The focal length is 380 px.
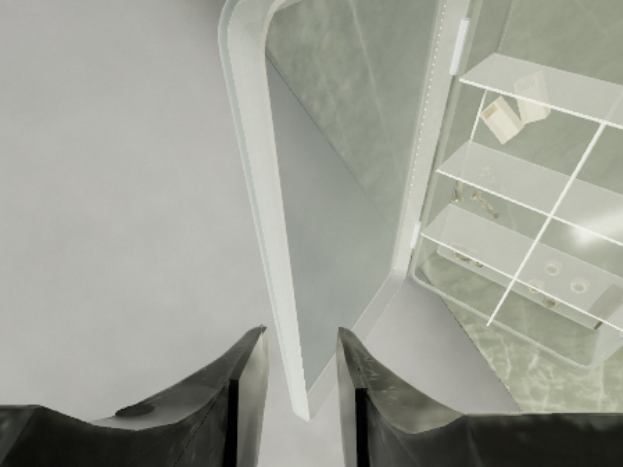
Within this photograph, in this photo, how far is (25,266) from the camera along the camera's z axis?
8.95 inches

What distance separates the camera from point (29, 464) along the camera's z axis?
0.031m

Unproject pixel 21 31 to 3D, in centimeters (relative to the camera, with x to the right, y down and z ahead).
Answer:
(-17.7, -11.9, 27.3)

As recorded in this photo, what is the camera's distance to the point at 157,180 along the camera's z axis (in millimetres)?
279

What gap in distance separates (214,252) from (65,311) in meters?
0.095

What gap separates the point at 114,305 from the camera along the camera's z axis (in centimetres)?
23.9

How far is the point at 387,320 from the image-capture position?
1.089 ft

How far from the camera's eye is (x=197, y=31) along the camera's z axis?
1.094ft

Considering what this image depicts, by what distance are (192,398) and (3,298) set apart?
0.665 feet

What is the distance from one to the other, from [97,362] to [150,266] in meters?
0.066

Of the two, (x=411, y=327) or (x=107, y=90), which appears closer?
(x=107, y=90)

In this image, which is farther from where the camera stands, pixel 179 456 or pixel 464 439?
pixel 179 456

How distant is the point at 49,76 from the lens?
271mm

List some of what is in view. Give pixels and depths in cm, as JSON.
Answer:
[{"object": "clear plastic container", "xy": [340, 229], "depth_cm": 16.7}]

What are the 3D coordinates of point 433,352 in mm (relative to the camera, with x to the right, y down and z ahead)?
(120, 120, 346)

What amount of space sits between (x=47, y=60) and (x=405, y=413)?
1.016 ft

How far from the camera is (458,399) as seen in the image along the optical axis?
343 mm
